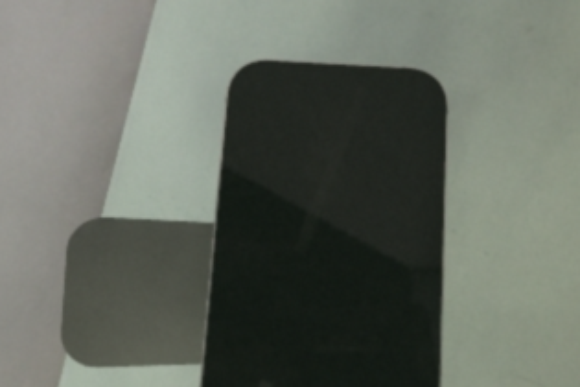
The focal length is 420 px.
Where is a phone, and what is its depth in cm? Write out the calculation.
Location: (343, 257)
Opposite edges: (206, 301), (443, 317)
Apparent size = √((443 - 206)² + (317 - 301)²) = 238 px
True size ≈ 7.1 cm
Depth = focal length · true size / apparent size = 420 · 7.1 / 238 = 12.5 cm
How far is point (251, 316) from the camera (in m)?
0.126
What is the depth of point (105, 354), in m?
0.187
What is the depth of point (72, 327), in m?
0.184
